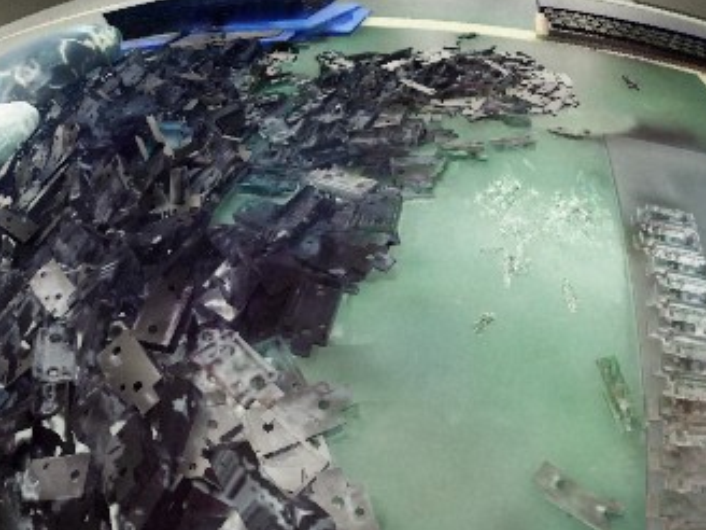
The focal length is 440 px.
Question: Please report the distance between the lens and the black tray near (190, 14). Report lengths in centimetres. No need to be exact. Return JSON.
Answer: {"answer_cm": 50}

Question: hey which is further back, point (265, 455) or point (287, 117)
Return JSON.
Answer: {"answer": "point (287, 117)"}

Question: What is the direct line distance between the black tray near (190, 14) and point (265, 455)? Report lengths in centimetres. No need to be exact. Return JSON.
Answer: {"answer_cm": 57}

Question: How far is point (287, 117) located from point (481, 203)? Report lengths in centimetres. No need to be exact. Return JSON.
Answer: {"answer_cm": 17}

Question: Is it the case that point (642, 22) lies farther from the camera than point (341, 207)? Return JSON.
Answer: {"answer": true}

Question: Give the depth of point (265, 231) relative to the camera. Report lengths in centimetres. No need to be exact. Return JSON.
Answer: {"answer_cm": 21}

